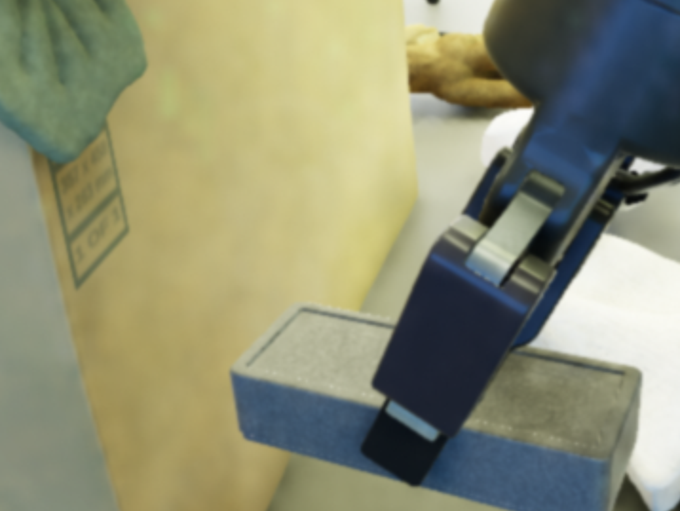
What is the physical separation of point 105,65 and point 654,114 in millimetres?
138

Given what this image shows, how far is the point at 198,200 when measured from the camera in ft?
1.220

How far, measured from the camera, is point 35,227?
0.273 meters

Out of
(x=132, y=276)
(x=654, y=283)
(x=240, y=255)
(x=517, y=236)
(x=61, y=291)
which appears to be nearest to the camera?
(x=517, y=236)

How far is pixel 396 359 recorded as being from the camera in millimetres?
261

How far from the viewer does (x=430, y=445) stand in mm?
305

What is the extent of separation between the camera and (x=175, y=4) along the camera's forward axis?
1.142 feet

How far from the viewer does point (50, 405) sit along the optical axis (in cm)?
30.1

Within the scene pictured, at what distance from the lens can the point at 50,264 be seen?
27.7 cm

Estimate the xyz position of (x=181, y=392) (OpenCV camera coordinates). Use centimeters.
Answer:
(-5.6, 4.8, 36.0)

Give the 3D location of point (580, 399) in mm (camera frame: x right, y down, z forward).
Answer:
(73, 44, 313)

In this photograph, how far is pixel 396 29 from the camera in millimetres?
674

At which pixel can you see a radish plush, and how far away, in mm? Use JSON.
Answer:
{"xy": [52, 73], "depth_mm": 259}

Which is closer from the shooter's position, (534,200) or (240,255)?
(534,200)

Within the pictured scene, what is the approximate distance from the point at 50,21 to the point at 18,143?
3.1 cm

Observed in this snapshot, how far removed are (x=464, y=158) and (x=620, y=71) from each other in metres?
0.576

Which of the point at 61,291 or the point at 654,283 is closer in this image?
the point at 61,291

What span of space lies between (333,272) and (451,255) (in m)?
0.319
